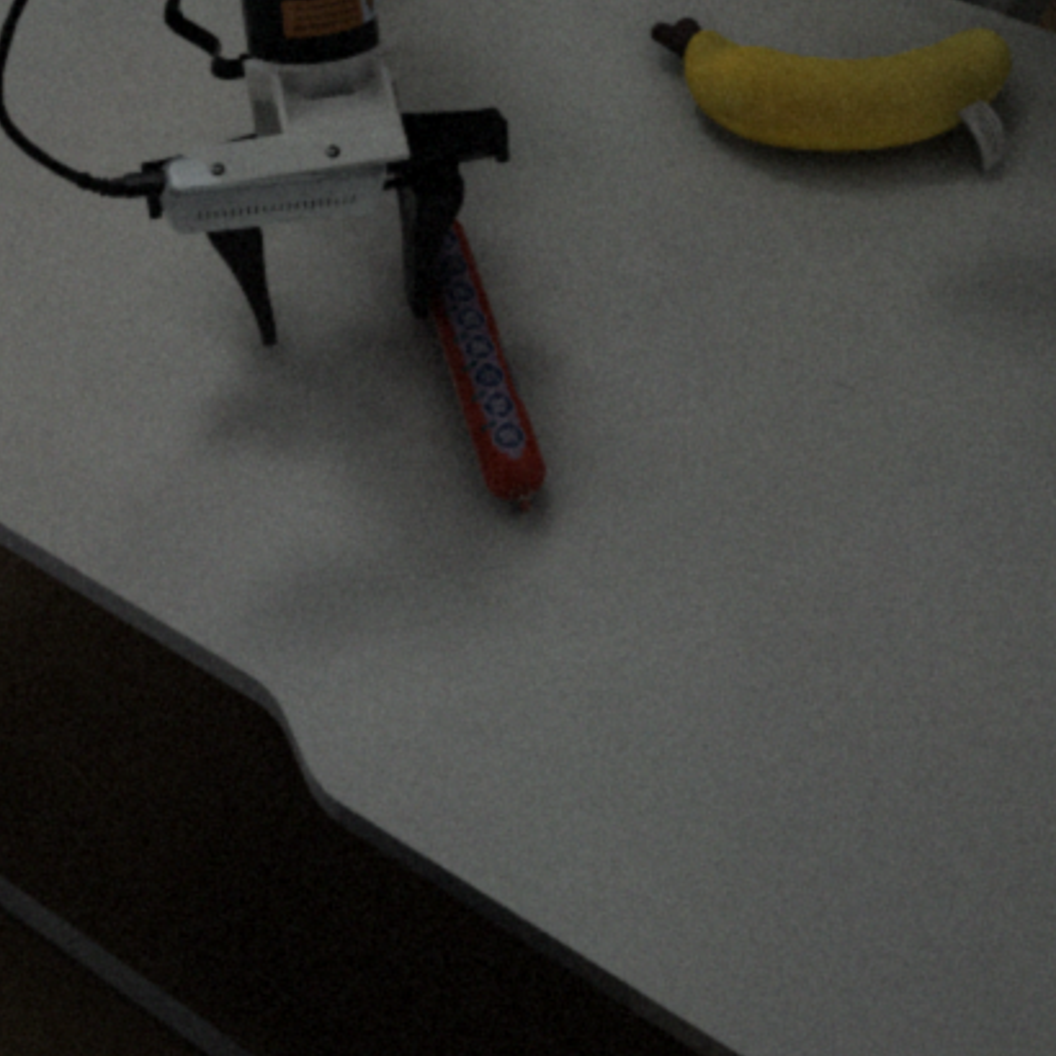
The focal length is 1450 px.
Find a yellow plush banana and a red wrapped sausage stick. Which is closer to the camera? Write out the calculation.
Yellow plush banana: pixel (856, 104), depth ≈ 73.6 cm
Red wrapped sausage stick: pixel (490, 367), depth ≈ 65.7 cm
Depths: 65.7 < 73.6
Closer: red wrapped sausage stick
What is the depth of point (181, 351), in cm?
70.3
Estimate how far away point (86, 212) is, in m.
0.759
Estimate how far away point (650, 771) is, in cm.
57.2
